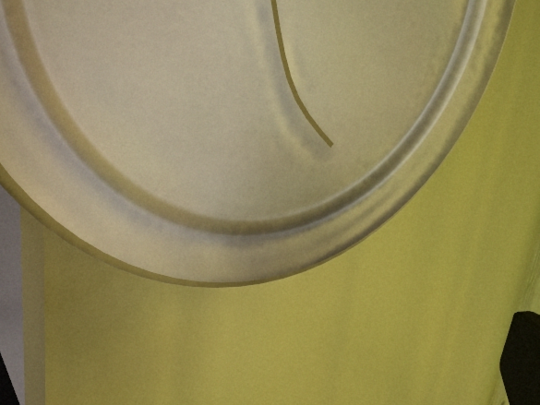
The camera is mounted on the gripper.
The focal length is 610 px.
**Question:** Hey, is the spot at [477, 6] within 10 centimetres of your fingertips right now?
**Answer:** Yes.

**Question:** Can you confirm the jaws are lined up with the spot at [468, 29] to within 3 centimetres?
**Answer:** No.

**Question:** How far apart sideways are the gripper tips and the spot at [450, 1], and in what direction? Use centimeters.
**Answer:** right 3.0

